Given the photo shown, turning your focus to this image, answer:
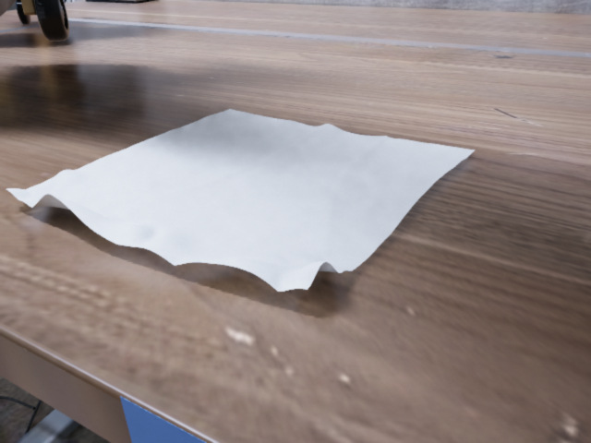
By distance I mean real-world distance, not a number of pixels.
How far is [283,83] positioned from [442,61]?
5.75 inches

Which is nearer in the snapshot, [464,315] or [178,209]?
[464,315]

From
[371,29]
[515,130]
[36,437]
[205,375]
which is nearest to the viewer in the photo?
[205,375]

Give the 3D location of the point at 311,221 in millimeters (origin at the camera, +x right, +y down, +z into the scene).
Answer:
(6, 0, 205)

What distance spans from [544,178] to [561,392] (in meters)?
0.133

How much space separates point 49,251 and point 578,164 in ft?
0.760

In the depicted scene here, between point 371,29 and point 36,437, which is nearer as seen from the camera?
point 371,29

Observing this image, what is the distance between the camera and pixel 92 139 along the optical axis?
30.4 centimetres

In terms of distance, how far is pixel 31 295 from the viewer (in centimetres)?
17.1

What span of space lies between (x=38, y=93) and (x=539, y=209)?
358 mm

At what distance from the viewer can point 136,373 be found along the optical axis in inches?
5.48

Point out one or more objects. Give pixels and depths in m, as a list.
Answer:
- white sheet (290, 229): 0.200 m

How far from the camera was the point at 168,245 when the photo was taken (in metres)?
0.184

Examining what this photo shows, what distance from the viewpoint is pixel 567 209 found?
0.694ft

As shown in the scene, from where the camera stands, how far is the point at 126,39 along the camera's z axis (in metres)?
0.609

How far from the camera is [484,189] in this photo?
23.0 centimetres

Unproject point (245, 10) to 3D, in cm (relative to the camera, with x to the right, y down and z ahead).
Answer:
(-7.6, -31.8, 80.7)

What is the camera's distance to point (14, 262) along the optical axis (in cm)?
19.0
